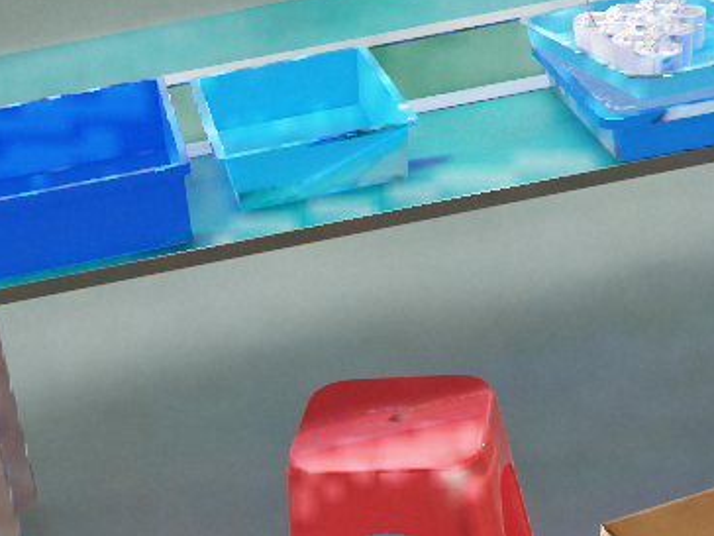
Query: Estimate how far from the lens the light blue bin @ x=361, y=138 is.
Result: 2.27m.
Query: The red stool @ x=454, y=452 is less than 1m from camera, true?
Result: No.
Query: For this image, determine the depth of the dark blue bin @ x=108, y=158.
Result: 2.54m.
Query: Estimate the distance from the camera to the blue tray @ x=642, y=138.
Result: 2.25m.
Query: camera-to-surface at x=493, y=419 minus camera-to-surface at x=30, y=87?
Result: -0.64m.
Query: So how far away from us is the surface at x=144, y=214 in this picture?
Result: 2.18m.
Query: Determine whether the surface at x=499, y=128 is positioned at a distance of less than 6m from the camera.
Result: Yes.
